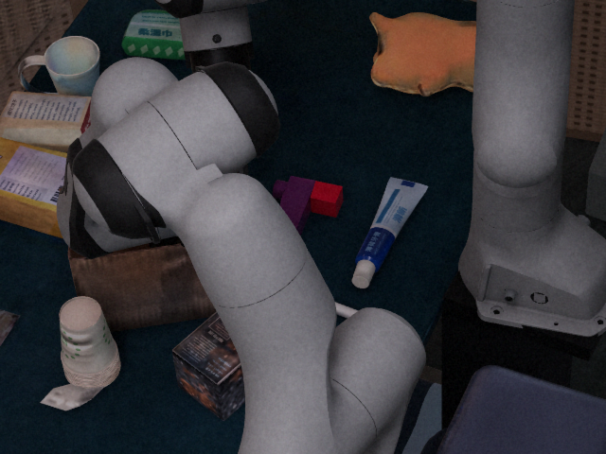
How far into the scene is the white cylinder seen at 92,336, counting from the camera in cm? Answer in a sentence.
The estimated depth of the white cylinder seen at 92,336 from the camera is 249 cm.

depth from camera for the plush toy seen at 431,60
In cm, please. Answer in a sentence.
The estimated depth of the plush toy seen at 431,60 from the camera is 278 cm.

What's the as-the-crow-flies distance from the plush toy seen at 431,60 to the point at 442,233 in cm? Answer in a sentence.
In the real scene, the plush toy seen at 431,60 and the point at 442,233 are separated by 26 cm, point to point.

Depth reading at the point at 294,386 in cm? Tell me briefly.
The depth at the point at 294,386 is 199 cm.

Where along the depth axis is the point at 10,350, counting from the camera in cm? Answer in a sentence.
The point at 10,350 lies at roughly 260 cm from the camera.

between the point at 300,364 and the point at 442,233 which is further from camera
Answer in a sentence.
Between the point at 442,233 and the point at 300,364, the one that lies farther from the camera is the point at 442,233.

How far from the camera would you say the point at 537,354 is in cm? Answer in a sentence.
In this image, the depth of the point at 537,354 is roughly 261 cm.

